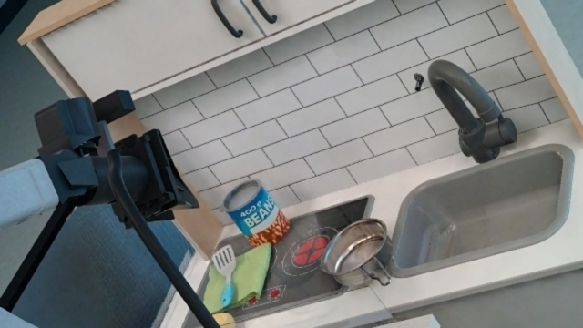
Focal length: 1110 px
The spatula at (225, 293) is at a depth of 5.0 ft.
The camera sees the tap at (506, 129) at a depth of 4.6 ft.
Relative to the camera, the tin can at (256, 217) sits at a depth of 5.1 ft.
